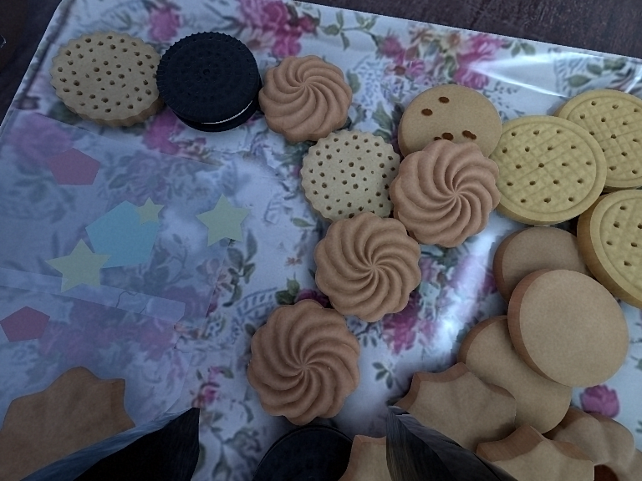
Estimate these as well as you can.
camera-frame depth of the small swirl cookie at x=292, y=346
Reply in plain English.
The small swirl cookie at x=292, y=346 appears at a camera distance of 82 millimeters.
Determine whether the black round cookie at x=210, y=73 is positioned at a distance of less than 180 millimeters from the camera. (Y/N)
Y
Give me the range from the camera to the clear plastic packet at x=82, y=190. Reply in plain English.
The range from the camera to the clear plastic packet at x=82, y=190 is 98 millimeters.
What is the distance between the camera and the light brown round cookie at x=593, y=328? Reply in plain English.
The distance between the lens and the light brown round cookie at x=593, y=328 is 82 millimeters.
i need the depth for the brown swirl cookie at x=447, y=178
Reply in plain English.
The distance between the lens and the brown swirl cookie at x=447, y=178 is 87 millimeters.
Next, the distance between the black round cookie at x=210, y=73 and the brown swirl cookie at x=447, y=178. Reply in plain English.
The segment joining the black round cookie at x=210, y=73 and the brown swirl cookie at x=447, y=178 has a length of 111 millimeters.
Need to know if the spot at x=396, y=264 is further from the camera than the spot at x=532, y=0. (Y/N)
N
